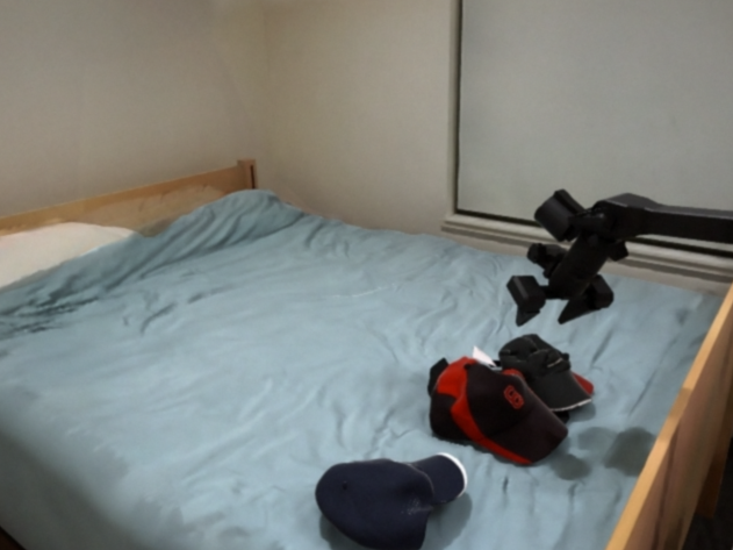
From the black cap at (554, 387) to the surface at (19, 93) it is 2.0 m.
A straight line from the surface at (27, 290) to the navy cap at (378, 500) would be 1.3 m long.
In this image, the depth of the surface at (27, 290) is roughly 1.7 m.
